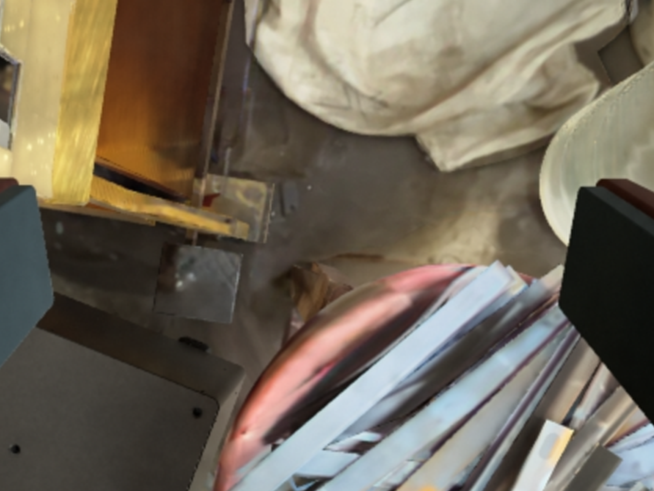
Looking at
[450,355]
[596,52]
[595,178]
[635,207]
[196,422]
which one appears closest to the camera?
[635,207]

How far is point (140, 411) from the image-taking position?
63.6 centimetres

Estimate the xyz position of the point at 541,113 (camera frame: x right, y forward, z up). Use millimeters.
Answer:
(323, 996, 198)

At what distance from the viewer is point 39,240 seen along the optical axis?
0.093 m

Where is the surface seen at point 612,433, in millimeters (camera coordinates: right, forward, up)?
(197, 451, -131)

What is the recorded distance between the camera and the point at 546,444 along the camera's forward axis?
0.443 meters

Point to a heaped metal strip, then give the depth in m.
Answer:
(367, 469), 0.456 m

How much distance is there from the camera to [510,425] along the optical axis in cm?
45.1

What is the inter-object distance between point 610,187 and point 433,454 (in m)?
0.399

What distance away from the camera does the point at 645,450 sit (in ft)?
1.515

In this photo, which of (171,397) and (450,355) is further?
(171,397)

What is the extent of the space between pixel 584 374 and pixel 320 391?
0.192 m

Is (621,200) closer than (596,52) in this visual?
Yes

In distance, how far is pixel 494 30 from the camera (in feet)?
3.272

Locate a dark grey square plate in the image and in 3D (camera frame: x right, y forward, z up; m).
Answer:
(214,281), at (-0.160, 0.887, -0.052)

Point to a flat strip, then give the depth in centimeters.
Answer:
(601, 429), 45.0 centimeters

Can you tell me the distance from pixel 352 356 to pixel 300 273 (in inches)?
17.10

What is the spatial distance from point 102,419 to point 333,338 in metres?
0.300

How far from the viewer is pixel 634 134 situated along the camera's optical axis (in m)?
0.694

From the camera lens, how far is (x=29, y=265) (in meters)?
0.089
